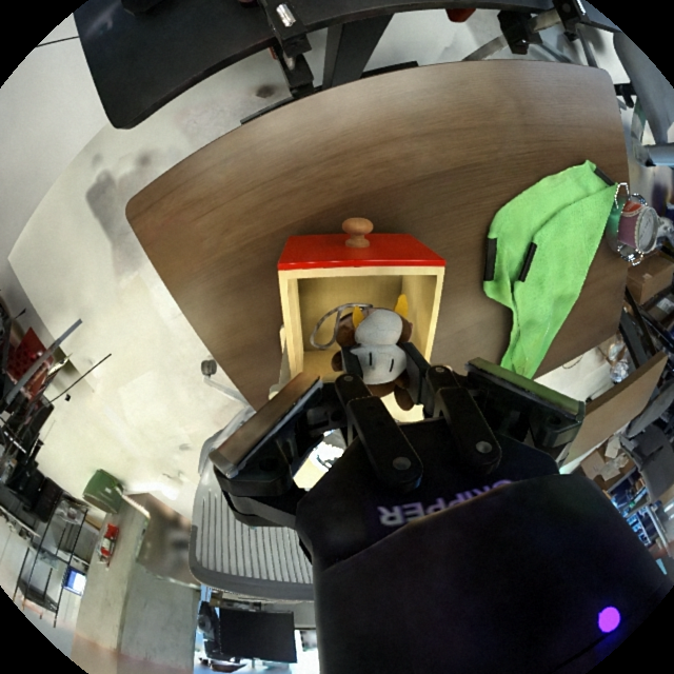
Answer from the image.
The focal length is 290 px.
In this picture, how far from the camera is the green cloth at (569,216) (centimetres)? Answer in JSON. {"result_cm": 25}
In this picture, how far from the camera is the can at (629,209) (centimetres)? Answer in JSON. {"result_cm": 21}
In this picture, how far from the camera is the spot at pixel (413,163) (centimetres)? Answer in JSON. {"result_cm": 23}
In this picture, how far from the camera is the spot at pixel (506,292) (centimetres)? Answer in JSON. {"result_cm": 28}
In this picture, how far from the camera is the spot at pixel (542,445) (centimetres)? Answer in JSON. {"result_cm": 8}
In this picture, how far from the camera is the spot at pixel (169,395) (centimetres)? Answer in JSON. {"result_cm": 127}
